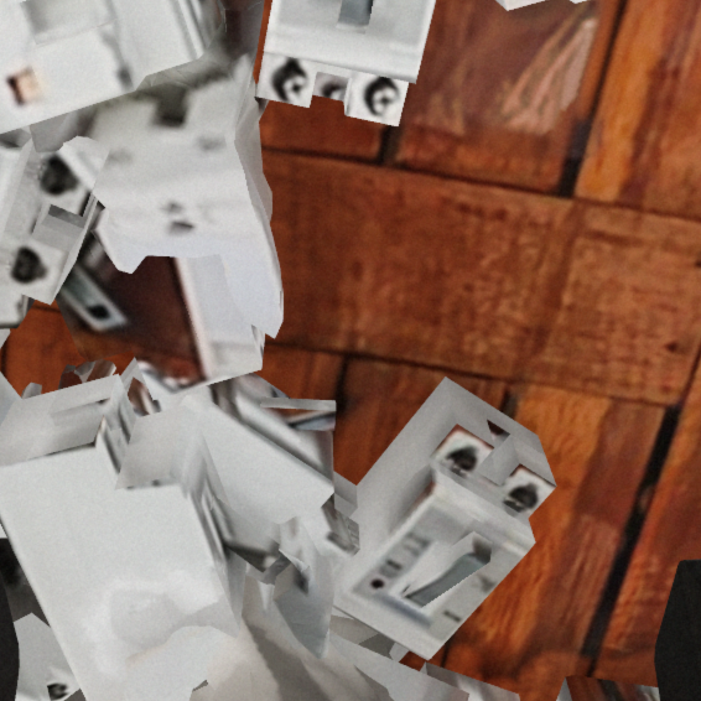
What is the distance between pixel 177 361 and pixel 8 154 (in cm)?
7.5

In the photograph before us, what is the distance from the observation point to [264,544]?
264 millimetres

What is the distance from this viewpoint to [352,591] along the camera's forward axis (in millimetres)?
282

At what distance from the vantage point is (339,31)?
0.746 ft

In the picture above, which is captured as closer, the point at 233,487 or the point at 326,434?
the point at 233,487

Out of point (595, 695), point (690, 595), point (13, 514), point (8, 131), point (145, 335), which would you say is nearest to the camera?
point (690, 595)

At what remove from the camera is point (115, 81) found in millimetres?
199

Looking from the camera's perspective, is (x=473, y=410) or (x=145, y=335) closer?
(x=145, y=335)

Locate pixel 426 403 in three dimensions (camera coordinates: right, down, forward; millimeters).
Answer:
(20, 14, 304)

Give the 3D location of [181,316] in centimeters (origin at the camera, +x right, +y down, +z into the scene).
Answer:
(-3.9, -0.8, 26.0)

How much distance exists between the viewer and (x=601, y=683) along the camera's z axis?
343 mm

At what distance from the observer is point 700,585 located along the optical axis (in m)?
0.097

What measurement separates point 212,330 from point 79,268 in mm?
33

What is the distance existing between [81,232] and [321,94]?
6.5cm

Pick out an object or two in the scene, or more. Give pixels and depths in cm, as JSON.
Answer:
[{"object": "white circuit breaker", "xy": [100, 4], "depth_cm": 20.2}]

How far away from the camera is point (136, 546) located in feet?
0.805

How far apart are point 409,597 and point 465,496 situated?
30mm

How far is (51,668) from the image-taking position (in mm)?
274
